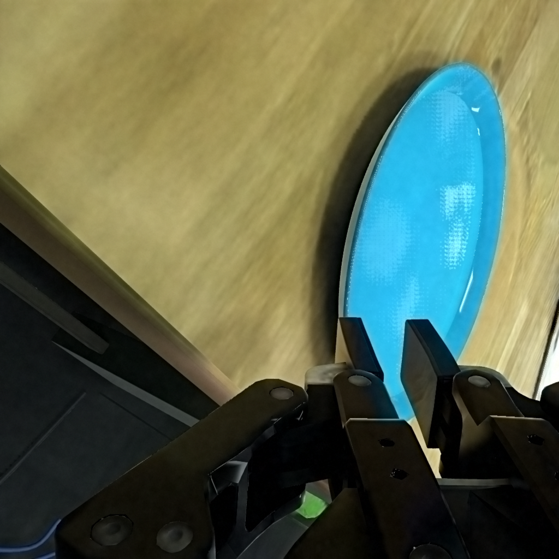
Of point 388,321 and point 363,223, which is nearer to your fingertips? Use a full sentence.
Of the two candidates, point 388,321 and point 363,223, the one nearest the TCP is point 363,223.
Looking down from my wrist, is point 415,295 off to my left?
no
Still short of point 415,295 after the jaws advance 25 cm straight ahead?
no
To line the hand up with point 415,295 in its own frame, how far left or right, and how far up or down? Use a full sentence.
The in-plane displacement from the gripper axis to point 415,295 amounts to 3.8 cm right and 2.2 cm down.
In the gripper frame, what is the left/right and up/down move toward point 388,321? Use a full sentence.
The sideways and vertical offset from the gripper's axis to point 388,321 is 2.1 cm right and 2.8 cm down.
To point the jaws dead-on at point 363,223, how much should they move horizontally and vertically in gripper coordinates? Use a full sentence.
The alignment correction needed for point 363,223 in the end effector's frame is 0.3 cm right and 2.5 cm up.
